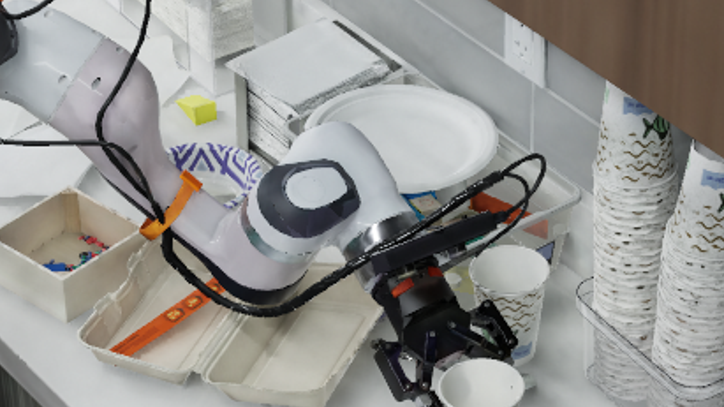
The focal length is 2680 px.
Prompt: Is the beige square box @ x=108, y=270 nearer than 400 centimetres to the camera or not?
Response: yep

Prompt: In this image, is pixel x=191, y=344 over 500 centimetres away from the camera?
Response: nope

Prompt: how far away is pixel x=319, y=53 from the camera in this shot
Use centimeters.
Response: around 326 centimetres

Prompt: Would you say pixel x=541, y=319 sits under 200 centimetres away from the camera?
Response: nope

